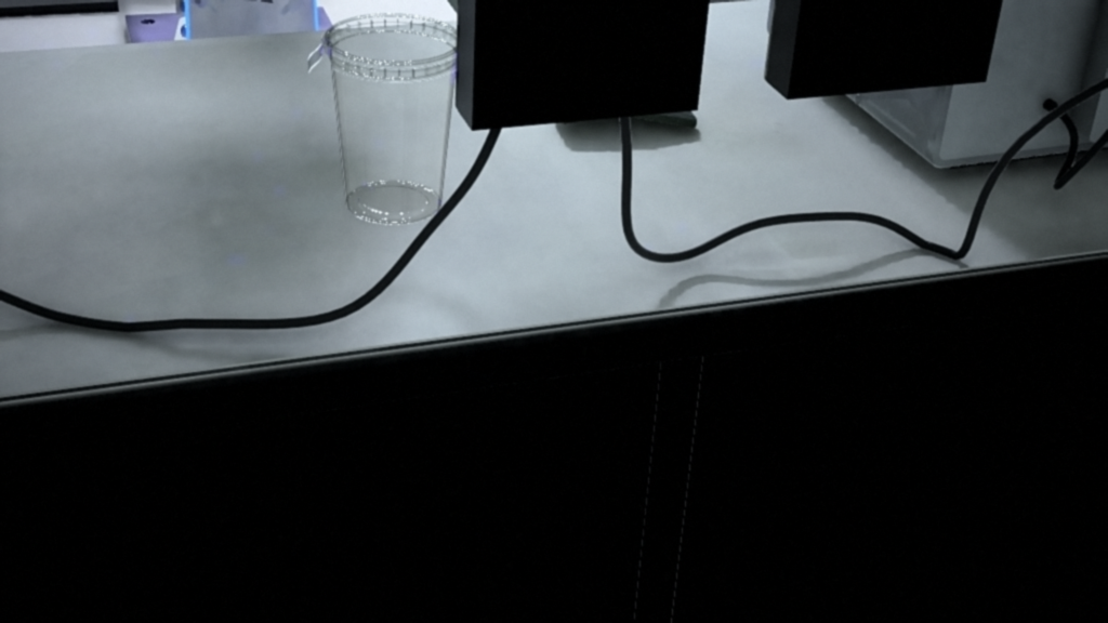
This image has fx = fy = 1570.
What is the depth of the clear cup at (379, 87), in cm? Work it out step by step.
Actual span ≈ 15.6 cm
Endpoints: (374, 222), (383, 13)
Apparent span = √((383 − 374)² + (222 − 13)²) = 209 px
Distance = focal length × actual span ÷ apparent span = 1570 × 15.6 ÷ 209 = 117.2 cm
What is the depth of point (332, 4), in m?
2.079
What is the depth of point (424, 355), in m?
1.015
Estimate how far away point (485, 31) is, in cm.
88.7
